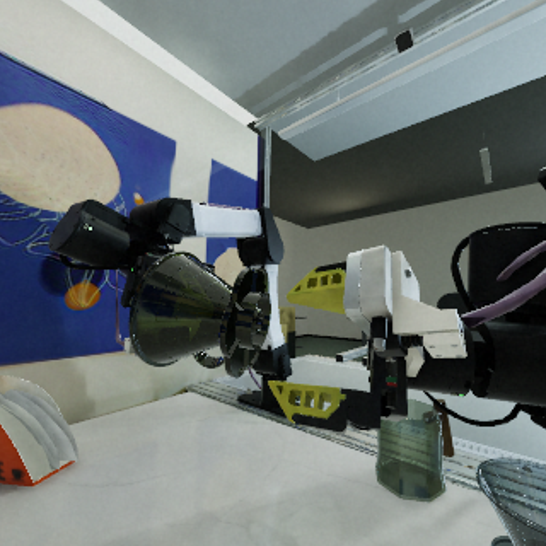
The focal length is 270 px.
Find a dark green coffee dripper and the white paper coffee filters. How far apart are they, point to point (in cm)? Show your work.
Dark green coffee dripper: pixel (171, 313), depth ≈ 20.9 cm
White paper coffee filters: pixel (65, 442), depth ≈ 40.3 cm
Gap in the image plane ≈ 33.9 cm
Depth gap = 40.3 - 20.9 = 19.4 cm
Straight-line distance = sqrt(gap in the image plane^2 + depth gap^2) = sqrt(33.9^2 + 19.4^2) = 39.1 cm
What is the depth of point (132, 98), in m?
0.73
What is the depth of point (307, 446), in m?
0.47
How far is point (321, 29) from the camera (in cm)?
74.3
